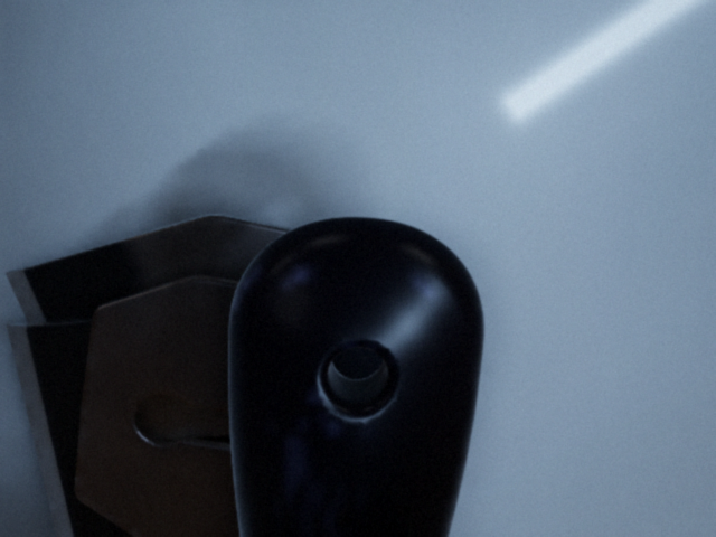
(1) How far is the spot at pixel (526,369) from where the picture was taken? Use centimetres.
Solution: 12.4 cm
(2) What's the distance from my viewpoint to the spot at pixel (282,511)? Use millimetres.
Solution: 83 mm
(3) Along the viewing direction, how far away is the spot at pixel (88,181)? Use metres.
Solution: 0.113 m
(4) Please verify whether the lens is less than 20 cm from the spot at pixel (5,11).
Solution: yes
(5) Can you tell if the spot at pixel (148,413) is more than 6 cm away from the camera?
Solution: yes
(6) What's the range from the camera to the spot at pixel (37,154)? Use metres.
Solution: 0.112 m
